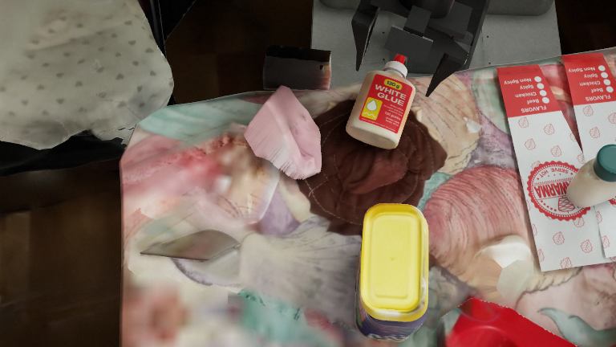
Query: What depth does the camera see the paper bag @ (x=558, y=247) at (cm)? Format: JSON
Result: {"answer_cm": 90.2}
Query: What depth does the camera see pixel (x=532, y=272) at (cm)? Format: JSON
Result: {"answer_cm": 89.7}
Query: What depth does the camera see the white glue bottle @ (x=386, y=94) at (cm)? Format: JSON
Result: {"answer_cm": 95.4}
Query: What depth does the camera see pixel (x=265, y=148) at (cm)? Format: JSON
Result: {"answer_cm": 93.1}
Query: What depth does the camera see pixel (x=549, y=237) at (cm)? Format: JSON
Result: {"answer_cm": 90.8}
